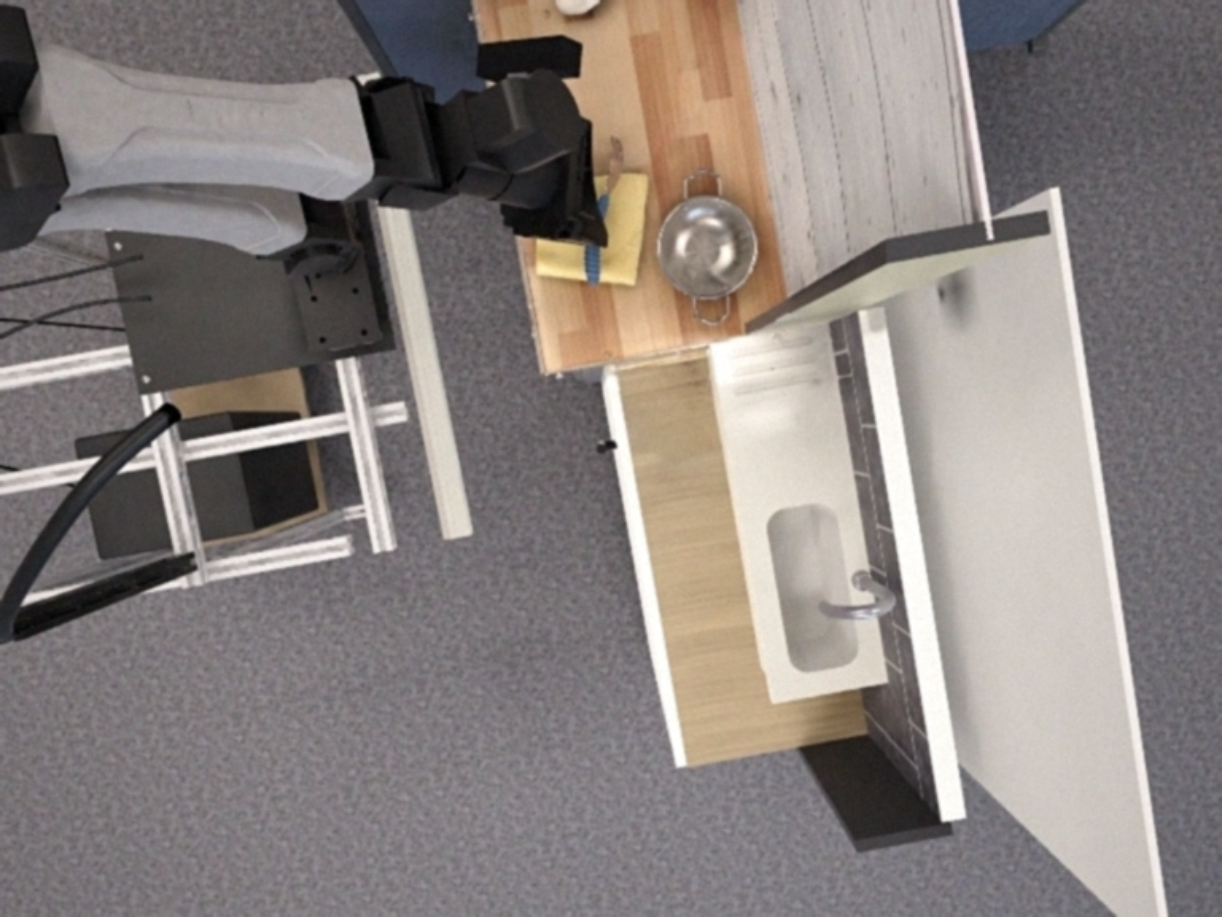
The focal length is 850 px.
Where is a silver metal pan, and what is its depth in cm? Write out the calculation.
Position in the image: (712, 250)
Endpoints: (662, 224), (752, 269)
Size in the image = sqrt((752 - 662)**2 + (269 - 224)**2) = 101 px
True size ~ 9.6 cm
Distance = focal length * true size / size in the image = 850 * 9.6 / 101 = 80.8 cm
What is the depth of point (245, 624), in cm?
145.7
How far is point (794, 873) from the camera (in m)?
1.498
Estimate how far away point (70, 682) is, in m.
1.457
